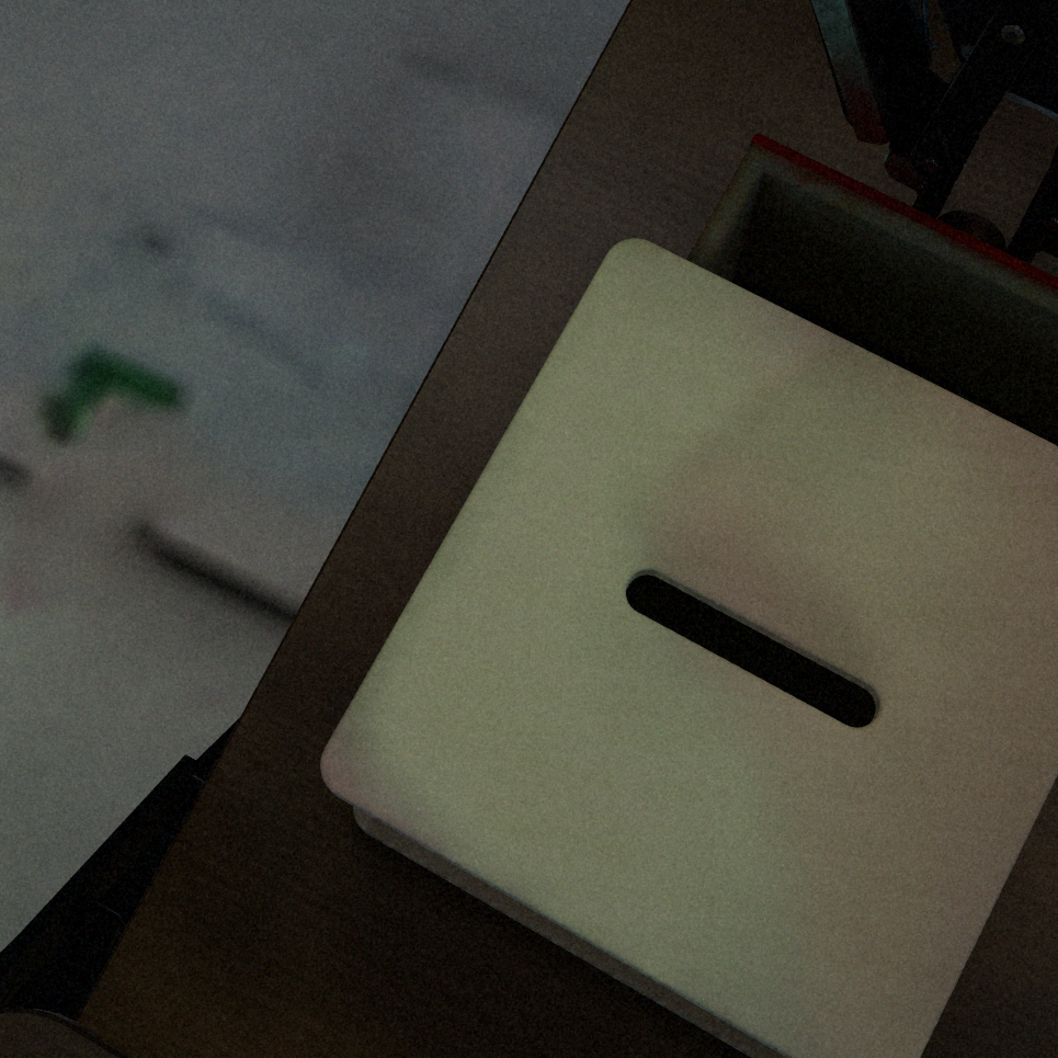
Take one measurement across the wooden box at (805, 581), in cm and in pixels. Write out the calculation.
Physical size: about 20.6 cm
Edges: (588, 962), (1003, 236)
Size in the image = sqrt((1003 - 588)^2 + (962 - 236)^2) = 836 px
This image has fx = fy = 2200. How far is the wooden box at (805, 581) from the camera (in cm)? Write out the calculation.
Depth = focal length * physical size / size in the image = 2200 * 20.6 / 836 = 54.2 cm
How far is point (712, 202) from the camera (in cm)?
66.0
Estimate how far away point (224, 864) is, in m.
0.614
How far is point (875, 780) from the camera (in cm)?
50.3
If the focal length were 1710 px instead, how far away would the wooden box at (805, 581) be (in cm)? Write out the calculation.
Depth = focal length * physical size / size in the image = 1710 * 20.6 / 836 = 42.1 cm
